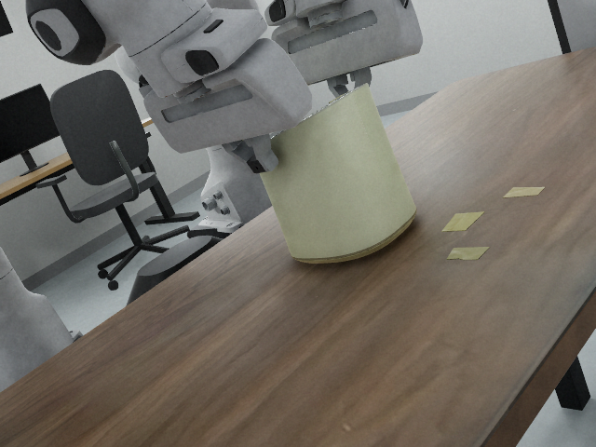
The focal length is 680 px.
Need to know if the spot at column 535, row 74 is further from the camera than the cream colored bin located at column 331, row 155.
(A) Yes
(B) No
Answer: A
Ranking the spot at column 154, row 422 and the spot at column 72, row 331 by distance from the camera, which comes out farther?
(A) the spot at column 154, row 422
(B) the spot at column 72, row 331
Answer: B
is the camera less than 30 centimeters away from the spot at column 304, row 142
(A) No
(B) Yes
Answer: A
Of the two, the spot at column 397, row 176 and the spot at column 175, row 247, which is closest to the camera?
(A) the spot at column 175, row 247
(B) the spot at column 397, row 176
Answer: B
